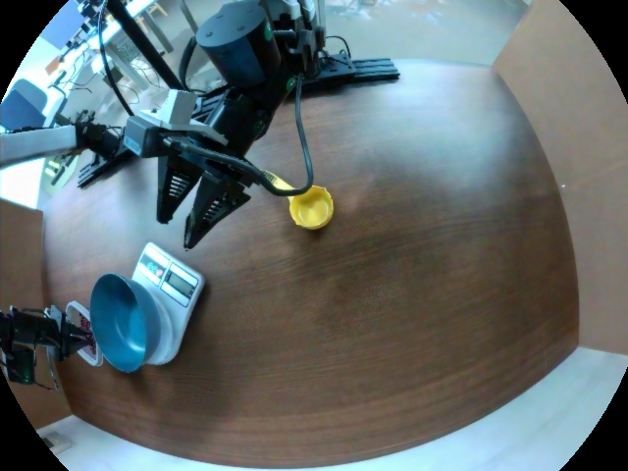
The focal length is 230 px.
The 3D distance between pixel x=260, y=207 and the yellow measuring scoop @ x=307, y=205 comes to 7.9 centimetres.
Subtracting the depth of the black cable @ x=130, y=113 from that of the yellow measuring scoop @ x=307, y=205 gives 17.3 centimetres.
In terms of distance to the camera, between pixel x=469, y=66 and the blue bowl @ x=125, y=334 the larger belongs to pixel x=469, y=66.
Seen from the camera, pixel x=291, y=356 lies at a depth of 33.8 centimetres.
From the lens, pixel x=260, y=207 is about 38.1 centimetres away.
In the real scene, the blue bowl @ x=125, y=334 and the black cable @ x=130, y=113 are separated by 38.8 centimetres, point to point.
